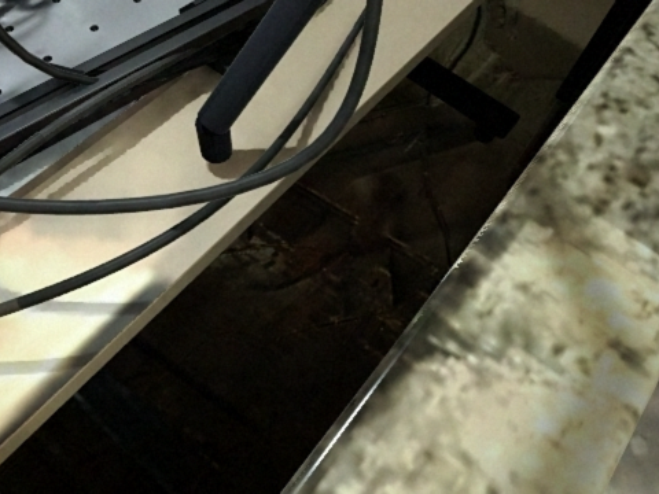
| farther one between pixel (110, 89) and pixel (545, 225) | pixel (110, 89) |
| pixel (654, 428) distance from viewpoint | 376 mm |
| pixel (460, 301) to pixel (613, 45) straight line | 910 mm |
| far object pixel (633, 50) vs pixel (613, 45) | pixel (613, 45) |
| pixel (110, 89) distance from pixel (545, 225) | 262 mm |
| Euclidean distance pixel (562, 203) to pixel (654, 428) | 206 mm |
